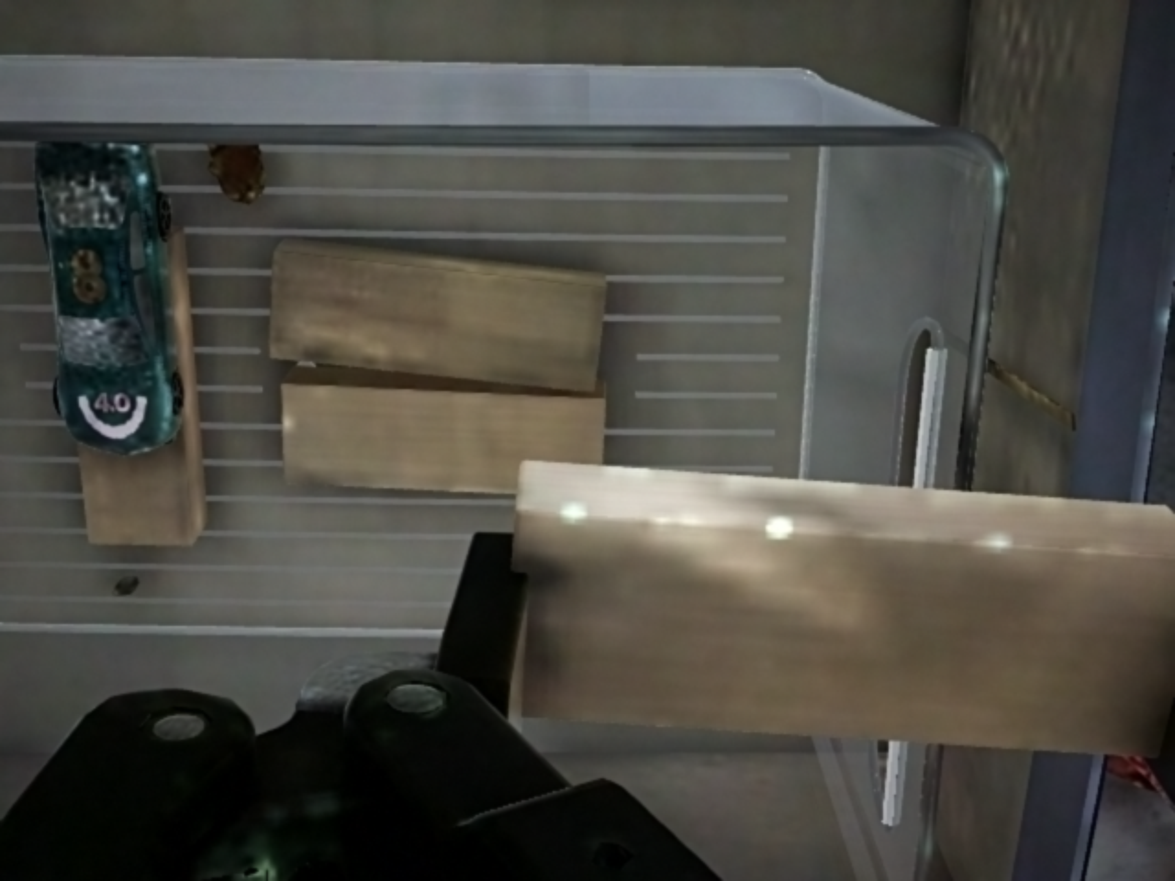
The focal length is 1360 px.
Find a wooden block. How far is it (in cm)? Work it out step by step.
Position in the image: (1062, 657)
Edge pixels: (835, 737), (852, 482)
Apparent size = sqrt((852 - 835)^2 + (737 - 482)^2) = 256 px
Physical size: about 2.8 cm
Depth = focal length * physical size / apparent size = 1360 * 2.8 / 256 = 14.9 cm
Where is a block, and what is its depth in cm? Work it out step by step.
Position in the image: (333, 294)
Edge pixels: (270, 296), (602, 333)
Apparent size = sqrt((602 - 270)^2 + (333 - 296)^2) = 334 px
Physical size: about 7.5 cm
Depth = focal length * physical size / apparent size = 1360 * 7.5 / 334 = 30.5 cm
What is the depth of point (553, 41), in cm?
30.6
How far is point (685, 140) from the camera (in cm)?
19.0
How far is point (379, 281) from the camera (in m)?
0.306
